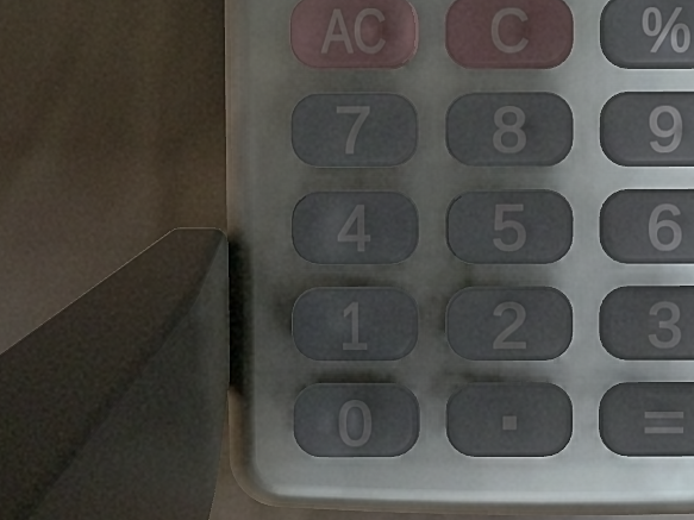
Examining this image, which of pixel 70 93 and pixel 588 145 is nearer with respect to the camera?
pixel 588 145

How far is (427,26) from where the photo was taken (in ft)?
0.36

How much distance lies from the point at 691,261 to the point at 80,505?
0.172ft

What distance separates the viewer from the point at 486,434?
0.11m

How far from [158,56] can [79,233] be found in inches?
0.79

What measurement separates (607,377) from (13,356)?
47 mm

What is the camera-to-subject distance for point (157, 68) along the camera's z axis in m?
0.14

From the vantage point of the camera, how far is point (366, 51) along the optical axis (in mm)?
108

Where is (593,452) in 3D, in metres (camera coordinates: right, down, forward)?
(0.020, 0.015, 0.112)

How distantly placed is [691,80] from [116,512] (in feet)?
0.18

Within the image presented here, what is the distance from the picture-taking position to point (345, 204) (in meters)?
0.11

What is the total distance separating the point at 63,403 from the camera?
83 mm

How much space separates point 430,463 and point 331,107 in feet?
0.10

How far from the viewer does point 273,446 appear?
0.372 ft

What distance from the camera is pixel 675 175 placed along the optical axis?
0.357 ft

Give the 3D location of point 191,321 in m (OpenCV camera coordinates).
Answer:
(-0.011, 0.004, 0.098)

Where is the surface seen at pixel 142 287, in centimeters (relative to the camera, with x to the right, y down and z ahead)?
(-1.4, 0.2, 10.0)

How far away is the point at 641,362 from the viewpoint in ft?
0.36
